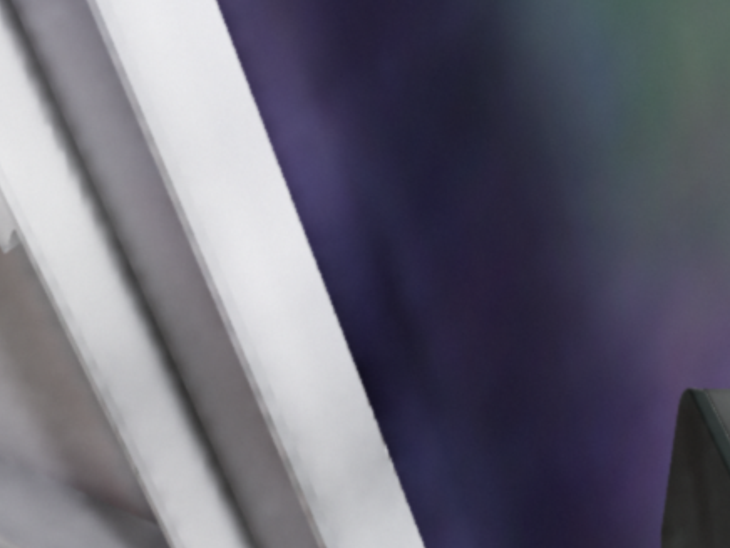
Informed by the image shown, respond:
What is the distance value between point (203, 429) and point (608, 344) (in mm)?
68

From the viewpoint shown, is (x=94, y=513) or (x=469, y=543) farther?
(x=94, y=513)

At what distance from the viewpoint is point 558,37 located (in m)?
0.221

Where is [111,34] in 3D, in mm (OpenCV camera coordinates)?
(-27, -25, 152)

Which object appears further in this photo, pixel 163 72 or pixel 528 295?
pixel 528 295

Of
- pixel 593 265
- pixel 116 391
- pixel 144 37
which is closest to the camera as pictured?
pixel 144 37

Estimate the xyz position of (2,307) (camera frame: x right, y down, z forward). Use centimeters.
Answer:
(-6.6, 0.6, 26.3)

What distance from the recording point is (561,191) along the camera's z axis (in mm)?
226

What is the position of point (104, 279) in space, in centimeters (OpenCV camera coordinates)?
(-3.7, 0.1, 20.3)

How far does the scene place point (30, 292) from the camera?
25.0 cm

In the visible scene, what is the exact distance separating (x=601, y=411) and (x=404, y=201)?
0.197 ft

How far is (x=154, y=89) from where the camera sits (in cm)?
15.6

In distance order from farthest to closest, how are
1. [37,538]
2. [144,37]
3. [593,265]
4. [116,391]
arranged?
[37,538] > [593,265] > [116,391] > [144,37]

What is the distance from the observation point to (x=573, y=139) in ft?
0.743

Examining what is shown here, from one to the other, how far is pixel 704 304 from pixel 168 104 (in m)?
0.131

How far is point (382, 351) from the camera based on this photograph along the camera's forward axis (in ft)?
0.666

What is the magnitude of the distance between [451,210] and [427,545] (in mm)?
50

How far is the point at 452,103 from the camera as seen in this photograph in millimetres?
207

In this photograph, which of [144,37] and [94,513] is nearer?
[144,37]

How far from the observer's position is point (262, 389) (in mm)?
173

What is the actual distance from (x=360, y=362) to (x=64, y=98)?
54 mm

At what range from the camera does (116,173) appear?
0.637ft

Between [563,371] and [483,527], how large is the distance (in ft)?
0.093
